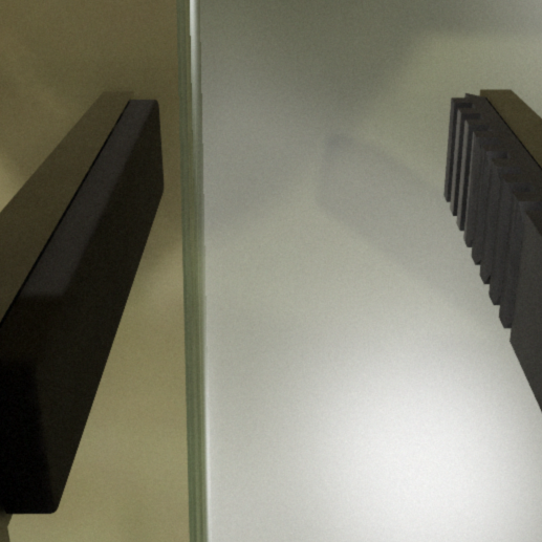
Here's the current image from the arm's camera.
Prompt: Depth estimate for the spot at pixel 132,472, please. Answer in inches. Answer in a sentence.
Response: The estimated depth of the spot at pixel 132,472 from the camera is 6.1 inches.

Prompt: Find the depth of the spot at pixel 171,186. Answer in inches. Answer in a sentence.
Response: The distance between the lens and the spot at pixel 171,186 is 5.7 inches.

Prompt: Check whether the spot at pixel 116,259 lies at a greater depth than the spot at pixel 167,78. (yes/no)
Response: No.

